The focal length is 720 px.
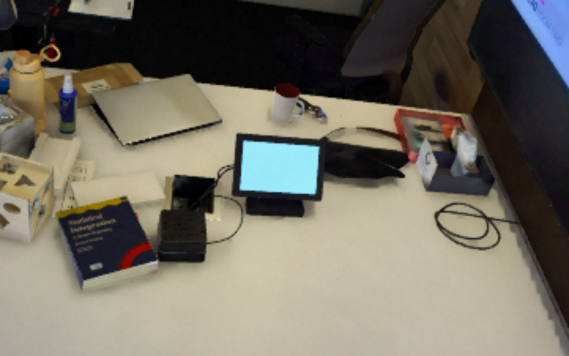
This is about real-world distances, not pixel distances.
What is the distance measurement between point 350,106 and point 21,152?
44.00 inches

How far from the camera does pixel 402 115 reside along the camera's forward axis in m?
2.554

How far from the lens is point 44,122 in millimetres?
2138

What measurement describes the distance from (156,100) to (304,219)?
0.632 metres

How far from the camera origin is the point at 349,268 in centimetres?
195.7

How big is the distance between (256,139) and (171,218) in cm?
32.7

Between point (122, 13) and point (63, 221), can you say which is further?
point (122, 13)

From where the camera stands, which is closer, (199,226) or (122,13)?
(199,226)

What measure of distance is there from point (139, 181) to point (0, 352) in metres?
0.615

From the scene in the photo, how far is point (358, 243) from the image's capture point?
2039 mm

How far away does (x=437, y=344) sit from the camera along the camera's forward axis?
71.38 inches

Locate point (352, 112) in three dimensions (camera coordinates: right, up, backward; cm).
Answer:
(23.9, 23.1, -254.1)

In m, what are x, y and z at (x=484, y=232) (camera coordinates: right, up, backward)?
(0.609, -0.166, -2.177)

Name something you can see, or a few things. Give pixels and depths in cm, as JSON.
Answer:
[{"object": "caddy", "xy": [434, 166], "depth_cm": 222.3}, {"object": "black bag", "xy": [368, 156], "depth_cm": 227.6}, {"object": "black touchscreen monitor", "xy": [267, 170], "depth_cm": 202.3}, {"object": "silver laptop", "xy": [156, 103], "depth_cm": 229.3}, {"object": "red tray", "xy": [449, 123], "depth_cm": 258.9}, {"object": "chair", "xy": [325, 59], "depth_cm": 333.8}]

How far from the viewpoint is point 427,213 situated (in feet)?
7.203

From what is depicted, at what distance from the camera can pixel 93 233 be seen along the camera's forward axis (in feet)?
5.983

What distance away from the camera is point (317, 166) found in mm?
2051

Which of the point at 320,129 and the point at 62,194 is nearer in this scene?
the point at 62,194
